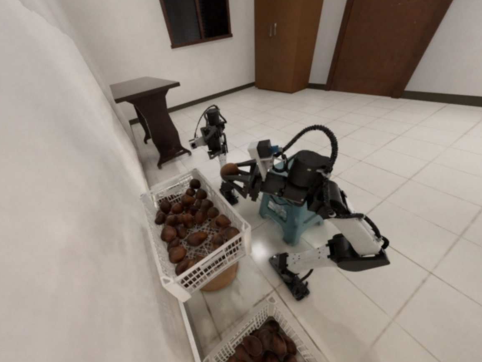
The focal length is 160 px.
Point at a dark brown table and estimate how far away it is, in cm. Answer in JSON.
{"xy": [148, 114], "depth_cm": 132.8}
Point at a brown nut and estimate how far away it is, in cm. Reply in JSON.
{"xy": [177, 254], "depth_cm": 51.5}
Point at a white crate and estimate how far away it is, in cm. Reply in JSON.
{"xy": [268, 304], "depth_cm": 57.5}
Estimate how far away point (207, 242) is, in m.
0.591
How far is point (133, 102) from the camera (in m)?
1.235
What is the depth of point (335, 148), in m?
0.269
